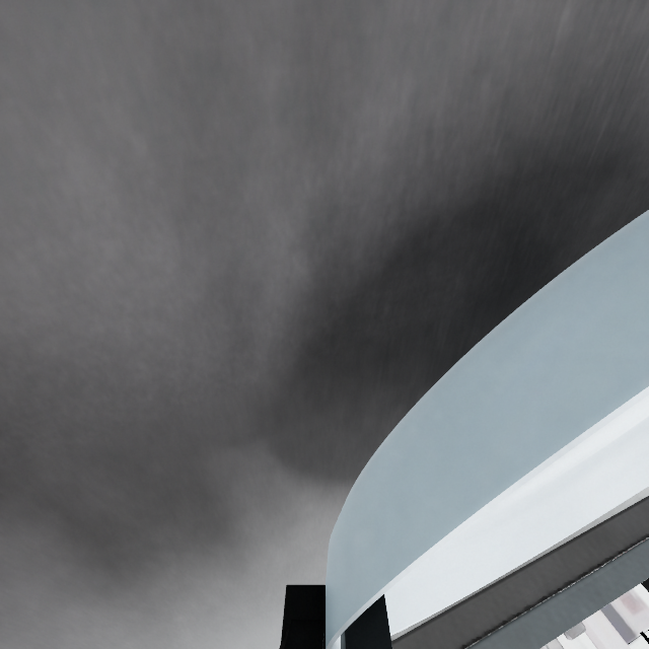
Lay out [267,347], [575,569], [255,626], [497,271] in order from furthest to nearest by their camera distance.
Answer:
1. [575,569]
2. [255,626]
3. [497,271]
4. [267,347]

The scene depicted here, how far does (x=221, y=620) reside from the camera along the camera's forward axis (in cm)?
24.9

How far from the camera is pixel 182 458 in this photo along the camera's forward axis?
13.9cm

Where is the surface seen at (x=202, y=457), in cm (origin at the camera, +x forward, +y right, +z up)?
(14.3, -4.0, -4.4)

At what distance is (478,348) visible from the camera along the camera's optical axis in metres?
0.07

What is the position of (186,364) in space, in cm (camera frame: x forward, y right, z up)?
(11.5, -3.7, -1.1)

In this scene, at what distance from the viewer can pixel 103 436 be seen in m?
0.12

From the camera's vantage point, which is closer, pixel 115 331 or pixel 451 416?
pixel 451 416

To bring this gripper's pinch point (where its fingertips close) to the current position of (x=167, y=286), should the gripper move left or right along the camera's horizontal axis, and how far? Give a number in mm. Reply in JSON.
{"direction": "left", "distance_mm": 37}

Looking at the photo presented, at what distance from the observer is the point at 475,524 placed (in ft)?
0.59

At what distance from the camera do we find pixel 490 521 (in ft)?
0.60

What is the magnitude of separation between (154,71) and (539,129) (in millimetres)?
95

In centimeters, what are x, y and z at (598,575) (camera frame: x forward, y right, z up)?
(59.5, 37.6, -34.4)

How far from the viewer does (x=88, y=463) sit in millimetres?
123

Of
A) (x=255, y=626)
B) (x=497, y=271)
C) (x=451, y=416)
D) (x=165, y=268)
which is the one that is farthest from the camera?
(x=255, y=626)

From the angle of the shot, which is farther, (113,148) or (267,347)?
(267,347)

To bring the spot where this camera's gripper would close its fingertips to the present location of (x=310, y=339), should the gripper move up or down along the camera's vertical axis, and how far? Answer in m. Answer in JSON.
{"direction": "up", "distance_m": 0.058}

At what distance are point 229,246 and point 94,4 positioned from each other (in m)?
0.05

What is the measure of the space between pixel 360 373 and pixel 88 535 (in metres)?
0.11

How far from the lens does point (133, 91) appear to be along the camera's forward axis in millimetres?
72

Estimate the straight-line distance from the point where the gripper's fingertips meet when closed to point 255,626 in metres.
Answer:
0.23

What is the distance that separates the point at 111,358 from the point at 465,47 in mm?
105

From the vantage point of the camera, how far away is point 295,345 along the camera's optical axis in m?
0.13

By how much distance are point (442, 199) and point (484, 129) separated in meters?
0.02

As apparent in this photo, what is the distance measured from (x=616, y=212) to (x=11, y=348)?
184 mm

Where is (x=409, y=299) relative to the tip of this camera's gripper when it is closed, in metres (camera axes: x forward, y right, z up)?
(0.031, 0.024, 0.070)

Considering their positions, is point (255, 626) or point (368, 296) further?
point (255, 626)
